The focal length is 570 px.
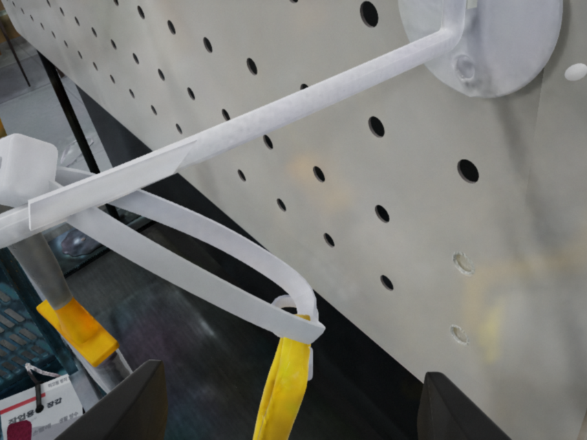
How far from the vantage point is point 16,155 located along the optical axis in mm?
68

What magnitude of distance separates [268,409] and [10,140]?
0.054 metres

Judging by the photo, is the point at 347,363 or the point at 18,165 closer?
the point at 18,165

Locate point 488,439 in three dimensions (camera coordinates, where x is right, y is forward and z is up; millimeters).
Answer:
(28, 81, -31)

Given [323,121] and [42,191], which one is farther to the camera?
[323,121]

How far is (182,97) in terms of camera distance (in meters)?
0.253

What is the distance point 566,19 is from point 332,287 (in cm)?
14.5

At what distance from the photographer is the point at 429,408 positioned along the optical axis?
0.103 m

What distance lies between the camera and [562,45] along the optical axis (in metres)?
0.093

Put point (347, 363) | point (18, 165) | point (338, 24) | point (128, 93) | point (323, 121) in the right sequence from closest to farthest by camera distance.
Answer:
point (18, 165) < point (338, 24) < point (323, 121) < point (128, 93) < point (347, 363)

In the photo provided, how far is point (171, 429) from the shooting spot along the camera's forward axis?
49.6 centimetres

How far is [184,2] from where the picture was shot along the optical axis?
20.1cm

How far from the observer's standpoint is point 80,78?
1.355 ft

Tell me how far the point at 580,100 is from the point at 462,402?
5.4cm

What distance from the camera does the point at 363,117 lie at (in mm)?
147

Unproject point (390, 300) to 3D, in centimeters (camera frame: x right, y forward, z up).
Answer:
(3.2, 18.6, -2.6)

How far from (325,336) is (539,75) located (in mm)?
367
